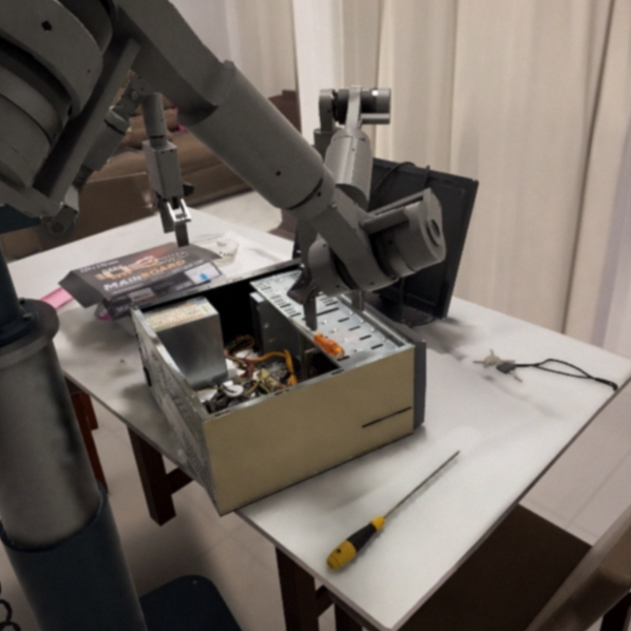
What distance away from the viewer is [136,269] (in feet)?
5.088

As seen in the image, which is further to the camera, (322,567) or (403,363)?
(403,363)

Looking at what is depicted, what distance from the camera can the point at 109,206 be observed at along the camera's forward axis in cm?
217.3

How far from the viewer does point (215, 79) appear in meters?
0.457

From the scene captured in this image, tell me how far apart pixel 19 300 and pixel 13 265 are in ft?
3.913

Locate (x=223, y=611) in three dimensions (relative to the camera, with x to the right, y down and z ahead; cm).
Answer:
(-20.5, 65.6, 143.6)

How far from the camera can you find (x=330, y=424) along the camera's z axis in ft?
3.382

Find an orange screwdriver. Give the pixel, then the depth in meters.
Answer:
[328,345], 1.064 meters

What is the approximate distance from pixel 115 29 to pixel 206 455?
668 mm

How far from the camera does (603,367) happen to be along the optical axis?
1273 mm

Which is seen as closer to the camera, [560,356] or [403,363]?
[403,363]

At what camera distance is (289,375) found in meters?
1.203

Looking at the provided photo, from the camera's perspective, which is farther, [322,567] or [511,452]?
[511,452]

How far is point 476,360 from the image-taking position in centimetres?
132.4

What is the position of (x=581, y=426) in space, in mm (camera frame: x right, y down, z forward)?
(466, 194, 1124)

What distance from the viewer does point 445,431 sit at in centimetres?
113.8

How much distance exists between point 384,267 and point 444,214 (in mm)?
720

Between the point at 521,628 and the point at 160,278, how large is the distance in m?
1.011
